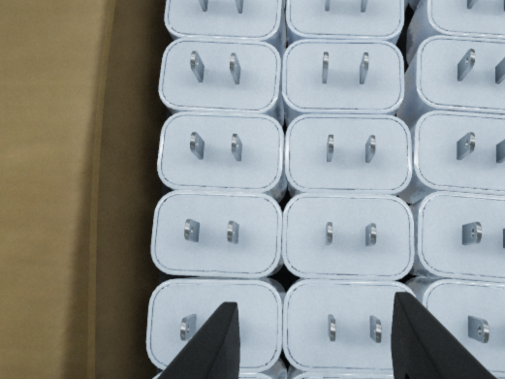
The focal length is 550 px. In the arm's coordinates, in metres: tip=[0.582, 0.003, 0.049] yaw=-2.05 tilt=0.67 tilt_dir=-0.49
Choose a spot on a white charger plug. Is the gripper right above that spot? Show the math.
White charger plug: at (229, 232)
Where the gripper would land: (311, 302)
Error right in the image ~ -0.024 m
Error up in the image ~ 0.020 m
Image right, in the arm's axes = (cos(yaw), sin(yaw)) = (cos(-2.05), sin(-2.05)) = (-0.461, -0.887)
Image up, in the arm's axes = (-sin(yaw), cos(yaw)) = (0.887, -0.461)
Move = error right * image right + error up * image up = -0.024 * (-0.461, -0.887) + 0.020 * (0.887, -0.461) = (0.029, 0.012) m
Target = tip + move = (0.582, 0.003) + (0.029, 0.012) = (0.611, 0.015) m
Distance to move = sqrt(0.029**2 + 0.012**2) = 0.031 m
Lined up (within 0.02 m)? 0.031 >= 0.02, so no
